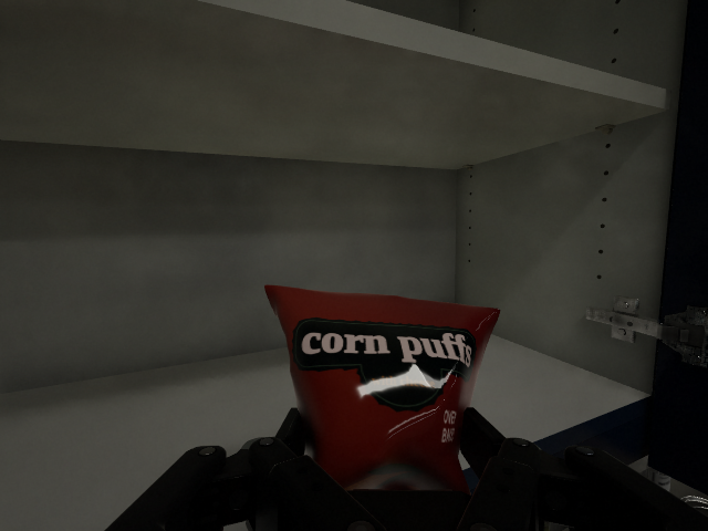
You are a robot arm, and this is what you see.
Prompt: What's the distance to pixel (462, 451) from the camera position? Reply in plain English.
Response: The camera sees pixel (462, 451) at a depth of 5.7 inches.

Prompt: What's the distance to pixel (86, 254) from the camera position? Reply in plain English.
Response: The camera sees pixel (86, 254) at a depth of 15.8 inches.

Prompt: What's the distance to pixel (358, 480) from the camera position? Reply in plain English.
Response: The camera sees pixel (358, 480) at a depth of 4.4 inches.

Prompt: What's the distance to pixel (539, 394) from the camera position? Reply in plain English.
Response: The camera sees pixel (539, 394) at a depth of 13.9 inches.

